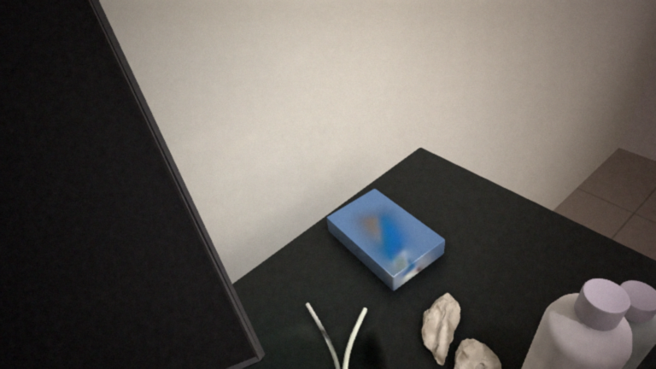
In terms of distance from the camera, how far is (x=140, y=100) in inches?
5.93

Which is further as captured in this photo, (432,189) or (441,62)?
(441,62)

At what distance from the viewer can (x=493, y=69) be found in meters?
0.765

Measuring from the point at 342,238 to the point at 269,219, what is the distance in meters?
0.131

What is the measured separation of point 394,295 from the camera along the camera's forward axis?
1.396ft

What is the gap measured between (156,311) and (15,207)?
80mm

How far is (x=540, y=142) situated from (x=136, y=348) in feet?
3.669

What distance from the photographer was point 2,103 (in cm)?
13.4

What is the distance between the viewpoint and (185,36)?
14.95 inches

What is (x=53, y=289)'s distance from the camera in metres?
0.175

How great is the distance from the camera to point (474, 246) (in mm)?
461

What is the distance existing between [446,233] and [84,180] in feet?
1.315

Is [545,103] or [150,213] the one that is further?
[545,103]

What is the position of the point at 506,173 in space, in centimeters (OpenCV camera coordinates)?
(44.7, -2.7, 103.9)

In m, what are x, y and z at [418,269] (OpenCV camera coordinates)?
(0.095, 0.090, 0.436)

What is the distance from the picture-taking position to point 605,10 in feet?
3.199

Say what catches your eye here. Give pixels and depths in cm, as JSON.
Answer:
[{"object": "white cable", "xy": [337, 363], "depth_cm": 37.3}, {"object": "blue carton", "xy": [390, 231], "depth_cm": 46.0}]
